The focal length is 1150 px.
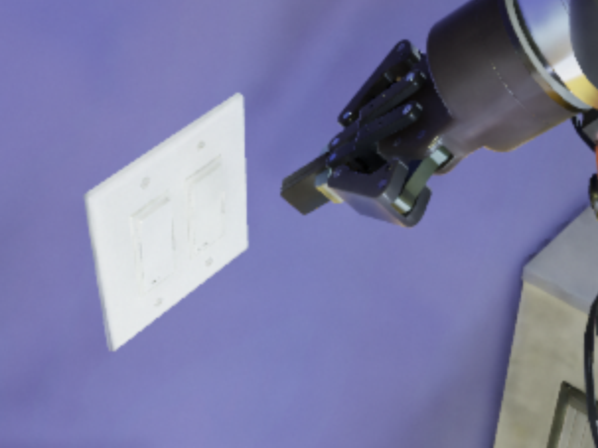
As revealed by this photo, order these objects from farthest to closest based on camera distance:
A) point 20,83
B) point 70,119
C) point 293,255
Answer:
point 293,255, point 70,119, point 20,83

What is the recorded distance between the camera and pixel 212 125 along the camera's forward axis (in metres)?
0.692

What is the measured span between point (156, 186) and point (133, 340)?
11.7 cm

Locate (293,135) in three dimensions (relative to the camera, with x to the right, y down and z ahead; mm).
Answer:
(-4, -59, 780)

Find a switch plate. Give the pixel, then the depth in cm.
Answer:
(131, 188), 65.7 cm

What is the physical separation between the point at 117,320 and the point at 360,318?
0.339 metres

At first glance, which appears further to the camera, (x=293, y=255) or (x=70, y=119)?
(x=293, y=255)

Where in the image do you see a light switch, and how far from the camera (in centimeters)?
[156, 269], 70.6 centimeters

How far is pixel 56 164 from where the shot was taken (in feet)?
1.992

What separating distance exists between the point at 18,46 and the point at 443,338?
0.720 metres

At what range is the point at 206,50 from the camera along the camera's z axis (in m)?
0.666

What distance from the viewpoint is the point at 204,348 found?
81.2cm

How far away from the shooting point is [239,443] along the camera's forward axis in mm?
923

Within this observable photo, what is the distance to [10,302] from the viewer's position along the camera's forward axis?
626 mm

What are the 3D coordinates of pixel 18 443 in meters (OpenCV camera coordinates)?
(-0.170, 0.133, 0.687)

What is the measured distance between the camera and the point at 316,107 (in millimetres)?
788

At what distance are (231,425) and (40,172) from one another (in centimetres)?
36.0

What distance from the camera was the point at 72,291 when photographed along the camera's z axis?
66.4 centimetres
